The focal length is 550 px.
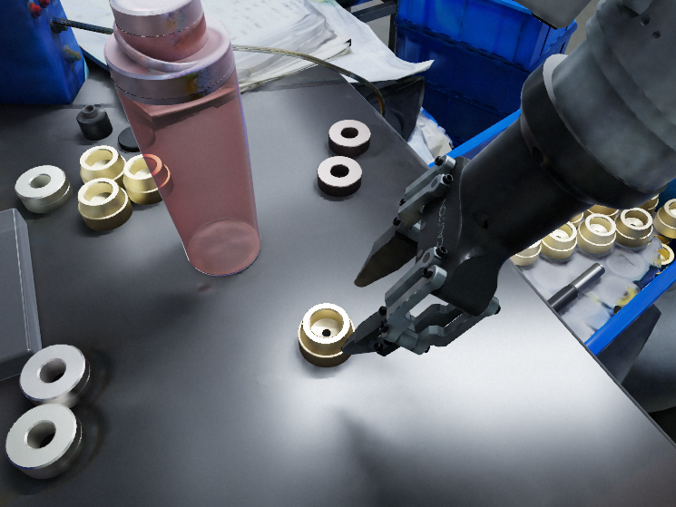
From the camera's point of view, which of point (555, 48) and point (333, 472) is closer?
point (333, 472)

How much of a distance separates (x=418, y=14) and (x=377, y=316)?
1009 millimetres

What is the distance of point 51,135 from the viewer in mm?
537

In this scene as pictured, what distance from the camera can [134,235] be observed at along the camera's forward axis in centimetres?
45.7

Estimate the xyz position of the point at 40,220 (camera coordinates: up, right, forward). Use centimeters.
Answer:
(2.8, -25.3, 46.8)

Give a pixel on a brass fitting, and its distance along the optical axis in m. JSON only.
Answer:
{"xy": [338, 328], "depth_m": 0.385}

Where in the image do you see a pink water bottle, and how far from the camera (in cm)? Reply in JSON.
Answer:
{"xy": [201, 141], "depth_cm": 32.1}

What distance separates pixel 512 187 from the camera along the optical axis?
0.745 feet

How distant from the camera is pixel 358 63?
88.7 centimetres

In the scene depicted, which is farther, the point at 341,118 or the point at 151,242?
the point at 341,118

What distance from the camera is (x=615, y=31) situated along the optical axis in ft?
0.579

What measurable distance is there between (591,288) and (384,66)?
1.611ft

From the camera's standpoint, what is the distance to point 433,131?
867 millimetres

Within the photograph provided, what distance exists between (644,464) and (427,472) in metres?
0.135

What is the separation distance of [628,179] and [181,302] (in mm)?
318

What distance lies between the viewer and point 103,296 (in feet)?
1.376

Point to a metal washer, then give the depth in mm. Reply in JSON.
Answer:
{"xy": [335, 142], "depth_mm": 511}

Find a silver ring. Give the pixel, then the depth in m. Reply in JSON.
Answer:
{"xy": [65, 391], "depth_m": 0.351}

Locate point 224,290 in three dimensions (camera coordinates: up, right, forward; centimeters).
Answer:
(-2.9, -8.7, 42.2)

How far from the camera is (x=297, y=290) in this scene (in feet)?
1.385

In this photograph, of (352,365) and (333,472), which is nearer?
(333,472)
